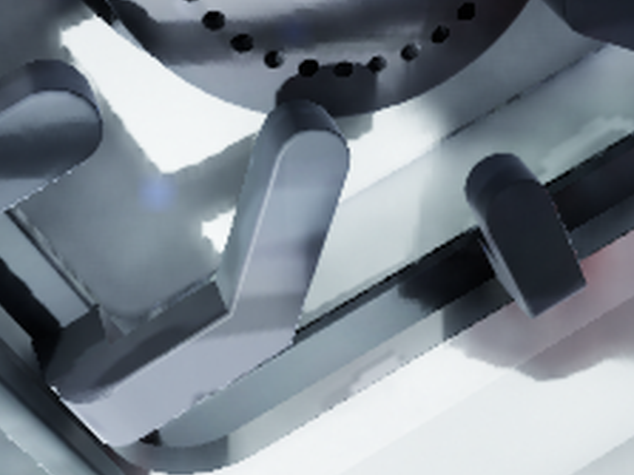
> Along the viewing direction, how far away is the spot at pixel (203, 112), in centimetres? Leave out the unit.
17.5
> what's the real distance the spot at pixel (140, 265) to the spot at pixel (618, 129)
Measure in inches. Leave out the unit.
2.9
